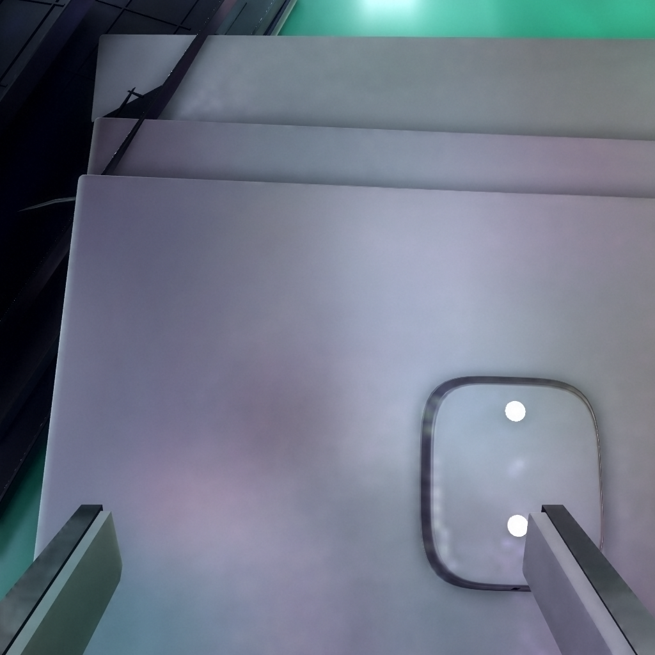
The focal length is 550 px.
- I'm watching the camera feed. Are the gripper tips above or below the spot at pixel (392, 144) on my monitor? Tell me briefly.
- The gripper tips appear below the spot at pixel (392, 144) in the photo.
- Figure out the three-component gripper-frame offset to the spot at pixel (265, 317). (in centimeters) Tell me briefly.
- The move is 2.5cm left, 1.1cm up and 13.0cm forward.
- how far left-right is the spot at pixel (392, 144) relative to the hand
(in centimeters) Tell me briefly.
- That's 3.2cm right.
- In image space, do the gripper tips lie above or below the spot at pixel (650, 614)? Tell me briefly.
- The gripper tips appear above the spot at pixel (650, 614) in the picture.
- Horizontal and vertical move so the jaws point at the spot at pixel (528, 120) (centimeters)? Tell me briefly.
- Correction is 10.1cm right and 9.4cm up.
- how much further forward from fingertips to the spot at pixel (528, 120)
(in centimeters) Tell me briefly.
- 19.8cm more.
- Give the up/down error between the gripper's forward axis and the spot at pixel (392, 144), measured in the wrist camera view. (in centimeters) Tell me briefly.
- 8.2cm up.
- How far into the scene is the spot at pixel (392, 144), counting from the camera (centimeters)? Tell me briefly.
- I'd estimate 25.9cm.
